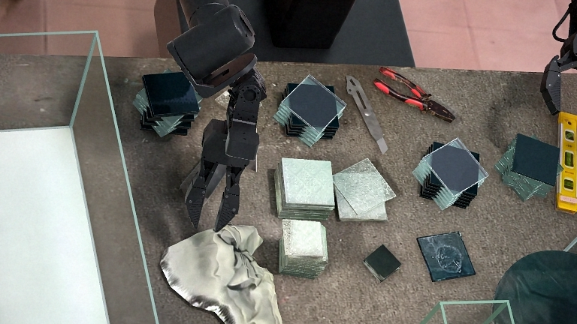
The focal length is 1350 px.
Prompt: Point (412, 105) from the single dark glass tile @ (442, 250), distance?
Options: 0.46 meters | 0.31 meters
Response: 0.31 meters

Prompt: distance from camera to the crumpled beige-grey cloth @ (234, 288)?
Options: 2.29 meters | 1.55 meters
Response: 2.29 meters

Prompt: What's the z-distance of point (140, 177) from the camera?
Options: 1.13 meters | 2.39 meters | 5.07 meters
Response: 2.39 meters

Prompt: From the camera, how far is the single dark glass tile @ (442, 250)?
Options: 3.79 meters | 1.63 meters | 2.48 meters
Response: 2.48 meters

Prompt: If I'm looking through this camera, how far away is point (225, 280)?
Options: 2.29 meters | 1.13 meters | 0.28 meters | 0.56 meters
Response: 2.29 meters

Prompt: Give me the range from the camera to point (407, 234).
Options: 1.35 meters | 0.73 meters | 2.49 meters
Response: 2.49 meters

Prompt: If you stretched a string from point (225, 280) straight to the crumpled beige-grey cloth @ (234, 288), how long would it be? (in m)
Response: 0.02 meters

